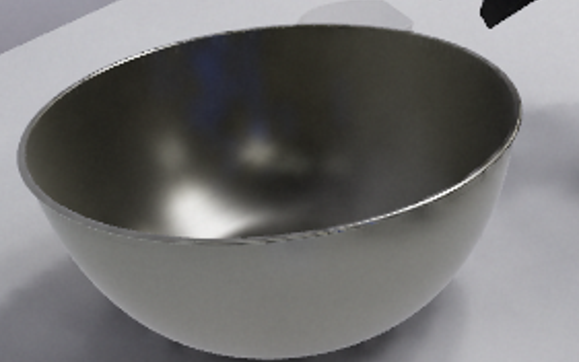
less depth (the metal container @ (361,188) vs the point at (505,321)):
the point at (505,321)
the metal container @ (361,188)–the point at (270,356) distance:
0.147 m
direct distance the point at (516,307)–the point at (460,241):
0.076 m
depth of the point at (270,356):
0.377 m
